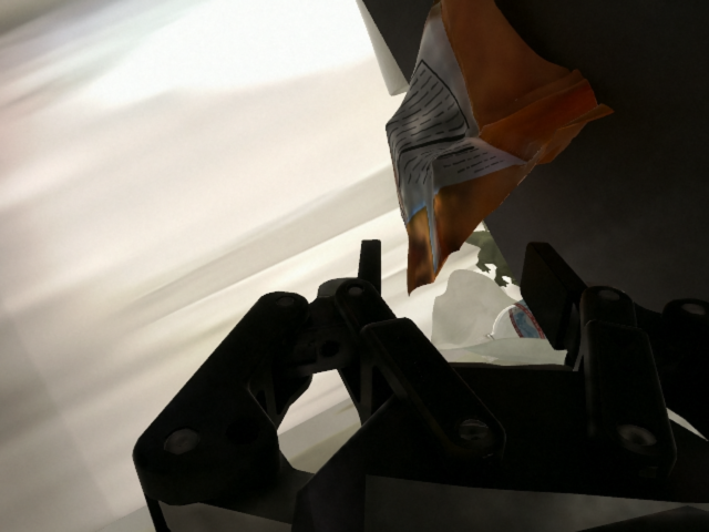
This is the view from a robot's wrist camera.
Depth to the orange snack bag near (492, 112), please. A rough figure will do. Close to 0.16 m.
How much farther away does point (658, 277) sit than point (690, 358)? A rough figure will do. Roughly 0.05 m.
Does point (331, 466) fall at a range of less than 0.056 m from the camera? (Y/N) N
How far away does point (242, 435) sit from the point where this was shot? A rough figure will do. Roughly 0.08 m.
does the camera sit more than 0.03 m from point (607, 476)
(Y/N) Y
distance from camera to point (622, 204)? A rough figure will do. Its depth is about 0.17 m.
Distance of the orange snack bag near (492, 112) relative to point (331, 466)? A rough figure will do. Around 0.14 m, point to point.
